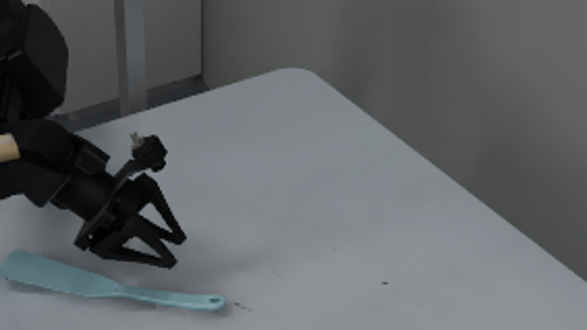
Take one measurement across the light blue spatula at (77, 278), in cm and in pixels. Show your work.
True size ≈ 25.7 cm
Edges: (2, 261), (217, 311)
Apparent size = √((217 − 2)² + (311 − 261)²) = 221 px
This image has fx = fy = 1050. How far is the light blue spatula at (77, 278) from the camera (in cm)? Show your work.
Distance = focal length × true size / apparent size = 1050 × 25.7 / 221 = 122.1 cm
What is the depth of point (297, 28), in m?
2.571
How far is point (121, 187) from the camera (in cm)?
112.2
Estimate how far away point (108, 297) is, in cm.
121.7
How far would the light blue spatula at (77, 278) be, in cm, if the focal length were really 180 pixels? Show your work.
Distance = focal length × true size / apparent size = 180 × 25.7 / 221 = 20.9 cm
